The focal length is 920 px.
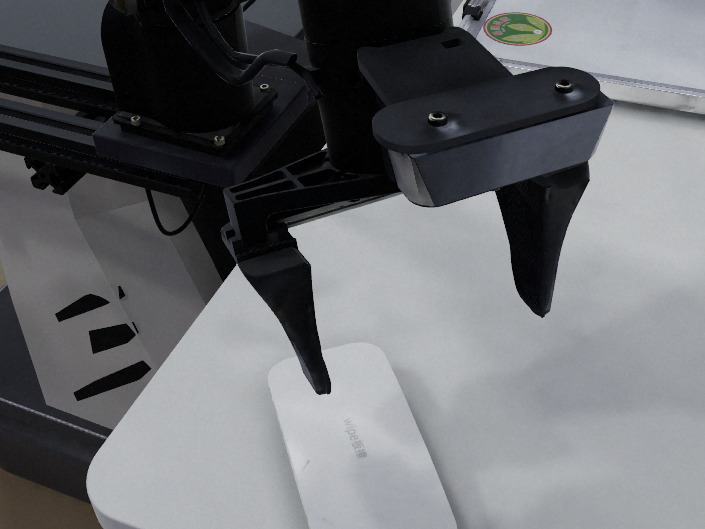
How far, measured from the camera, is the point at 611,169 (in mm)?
614

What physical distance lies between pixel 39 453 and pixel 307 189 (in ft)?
3.357

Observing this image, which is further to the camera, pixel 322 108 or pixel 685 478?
pixel 685 478

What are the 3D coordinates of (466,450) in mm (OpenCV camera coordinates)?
(56, 91, 452)

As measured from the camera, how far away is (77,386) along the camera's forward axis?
1.167 metres

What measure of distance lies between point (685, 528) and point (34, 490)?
1.147 meters

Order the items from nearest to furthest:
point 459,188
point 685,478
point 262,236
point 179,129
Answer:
point 459,188, point 262,236, point 685,478, point 179,129

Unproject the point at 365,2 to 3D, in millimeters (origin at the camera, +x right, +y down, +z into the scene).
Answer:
(4, -91, 320)

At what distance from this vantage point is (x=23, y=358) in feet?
4.214

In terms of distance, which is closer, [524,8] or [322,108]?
[322,108]

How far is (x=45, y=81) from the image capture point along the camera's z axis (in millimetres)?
777

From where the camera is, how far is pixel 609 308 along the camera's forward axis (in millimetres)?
519

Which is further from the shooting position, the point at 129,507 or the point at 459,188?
the point at 129,507

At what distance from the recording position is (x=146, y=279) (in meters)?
1.021

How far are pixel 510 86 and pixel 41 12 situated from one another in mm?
689

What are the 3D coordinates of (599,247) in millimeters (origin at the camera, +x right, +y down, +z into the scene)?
(150, -10, 557)

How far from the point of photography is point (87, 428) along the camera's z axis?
3.907 ft

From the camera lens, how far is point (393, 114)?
292 mm

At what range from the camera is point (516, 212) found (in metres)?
0.409

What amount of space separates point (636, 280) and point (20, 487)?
1102mm

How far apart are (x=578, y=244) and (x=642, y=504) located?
0.597ft

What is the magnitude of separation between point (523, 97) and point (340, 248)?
279 mm

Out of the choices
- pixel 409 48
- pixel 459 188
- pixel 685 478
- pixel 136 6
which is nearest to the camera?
pixel 459 188
